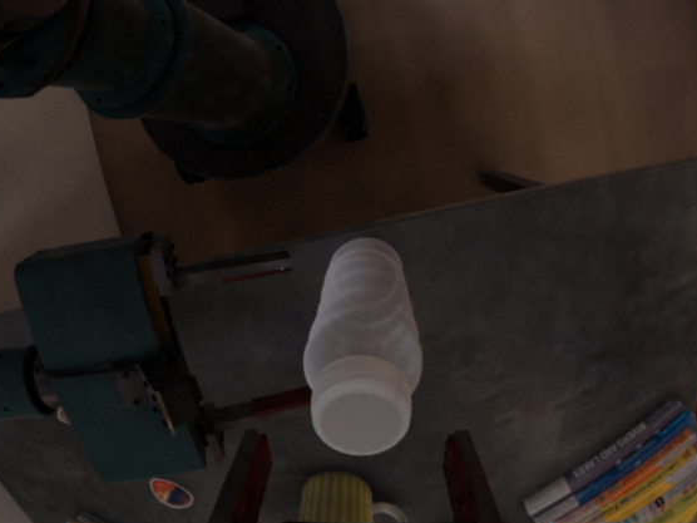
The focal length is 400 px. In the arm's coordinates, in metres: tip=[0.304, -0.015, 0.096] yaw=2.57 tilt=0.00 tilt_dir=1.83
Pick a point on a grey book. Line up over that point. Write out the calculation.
Grey book: at (544, 497)
Spot straight below the gripper: (357, 427)
Gap right in the image ~ 0.225 m
Gap up in the image ~ -0.302 m
Image right, in the arm's axes = (cos(yaw), sin(yaw)) = (cos(2.57), sin(2.57)) = (-0.841, 0.541)
Image up, in the arm's axes = (-sin(yaw), cos(yaw)) = (-0.541, -0.841)
Move = gap right * image right + gap up * image up = 0.225 * (-0.841, 0.541) + (-0.302) * (-0.541, -0.841) = (-0.026, 0.376) m
Goal = tip + move = (0.304, -0.015) + (-0.026, 0.376) = (0.278, 0.361) m
Length of the move = sqrt((-0.026)**2 + 0.376**2) = 0.377 m
Already lined up (within 0.02 m)? 0.377 >= 0.02, so no
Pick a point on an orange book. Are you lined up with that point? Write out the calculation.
Orange book: at (609, 497)
Spot straight below the gripper: (357, 427)
Gap right in the image ~ 0.297 m
Gap up in the image ~ -0.283 m
Image right, in the arm's axes = (cos(yaw), sin(yaw)) = (cos(2.57), sin(2.57)) = (-0.841, 0.541)
Image up, in the arm's axes = (-sin(yaw), cos(yaw)) = (-0.541, -0.841)
Move = gap right * image right + gap up * image up = 0.297 * (-0.841, 0.541) + (-0.283) * (-0.541, -0.841) = (-0.097, 0.399) m
Goal = tip + move = (0.304, -0.015) + (-0.097, 0.399) = (0.207, 0.384) m
Length of the move = sqrt((-0.097)**2 + 0.399**2) = 0.411 m
Lined up (within 0.02 m)? 0.411 >= 0.02, so no
